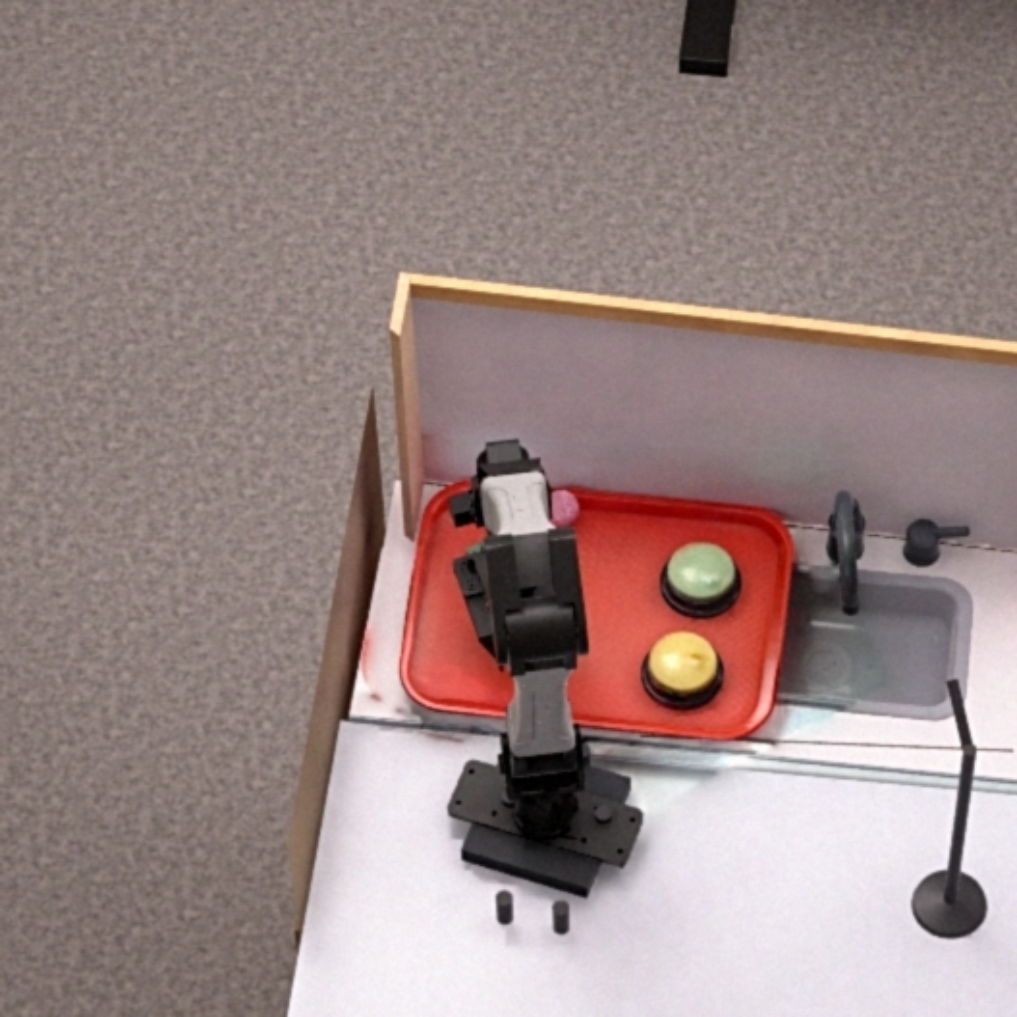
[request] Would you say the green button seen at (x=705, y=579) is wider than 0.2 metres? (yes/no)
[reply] No
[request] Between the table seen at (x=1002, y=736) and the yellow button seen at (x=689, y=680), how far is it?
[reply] Just about 0.34 metres.
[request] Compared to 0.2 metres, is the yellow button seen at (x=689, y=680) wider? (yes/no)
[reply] No
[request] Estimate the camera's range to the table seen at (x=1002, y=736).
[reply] It's 4.42 metres away.
